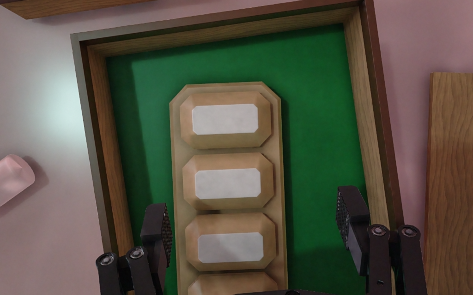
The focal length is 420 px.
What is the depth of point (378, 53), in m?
0.19
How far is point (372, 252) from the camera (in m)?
0.14
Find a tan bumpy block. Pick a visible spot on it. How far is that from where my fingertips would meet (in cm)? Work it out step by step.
Where the fingertips would meet: pixel (253, 215), depth ~ 17.2 cm
Tan bumpy block: pixel (231, 179), depth ~ 19.6 cm
Forward = object depth - fingertip depth = 19.6 - 17.2 = 2.4 cm
Right of the fingertips ~ -0.9 cm
Down from the fingertips ~ -1.3 cm
Straight-line distance = sqrt(forward**2 + right**2 + down**2) = sqrt(2.4**2 + (-0.9)**2 + (-1.3)**2) = 2.9 cm
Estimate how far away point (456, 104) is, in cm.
26.4
